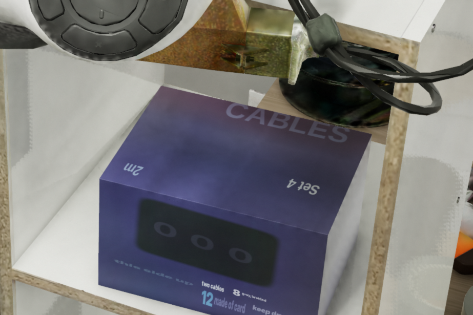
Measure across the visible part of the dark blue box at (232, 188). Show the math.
Actual size ≈ 16.9 cm
Edges: (204, 312), (251, 106)
Apparent size = √((251 − 204)² + (312 − 106)²) = 211 px
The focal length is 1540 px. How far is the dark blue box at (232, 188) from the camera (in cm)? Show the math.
Distance from the camera = focal length × actual size / apparent size = 1540 × 16.9 / 211 = 123.3 cm
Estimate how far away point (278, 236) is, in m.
1.121
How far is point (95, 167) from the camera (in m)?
1.332
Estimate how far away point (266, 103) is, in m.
2.092
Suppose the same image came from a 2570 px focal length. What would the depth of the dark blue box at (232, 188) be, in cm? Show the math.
Distance from the camera = focal length × actual size / apparent size = 2570 × 16.9 / 211 = 205.8 cm
